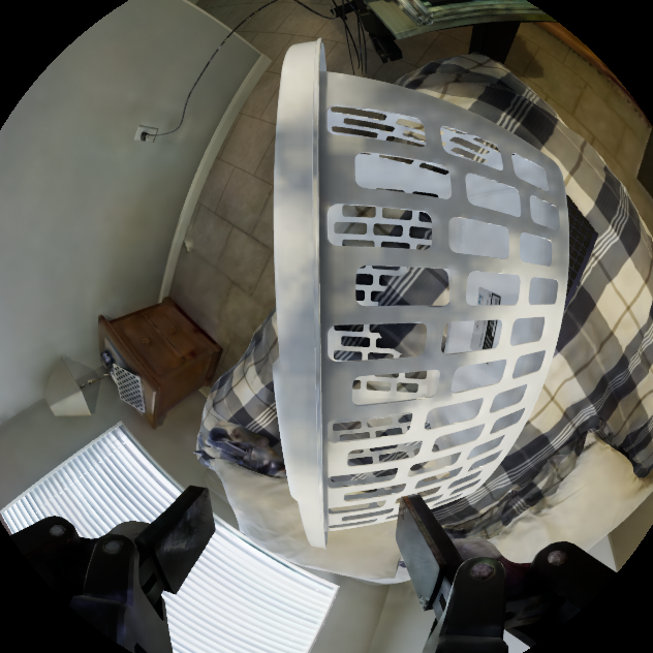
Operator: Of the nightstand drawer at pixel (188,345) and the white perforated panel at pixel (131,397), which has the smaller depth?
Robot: white perforated panel
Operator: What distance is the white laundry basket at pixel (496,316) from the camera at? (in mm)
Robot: 158
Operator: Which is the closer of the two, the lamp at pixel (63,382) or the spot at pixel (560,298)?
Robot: spot at pixel (560,298)
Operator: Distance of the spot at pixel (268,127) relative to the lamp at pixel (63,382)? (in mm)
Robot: 1819
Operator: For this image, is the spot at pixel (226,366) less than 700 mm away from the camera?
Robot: no
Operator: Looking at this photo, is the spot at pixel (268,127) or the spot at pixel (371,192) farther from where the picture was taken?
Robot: spot at pixel (268,127)
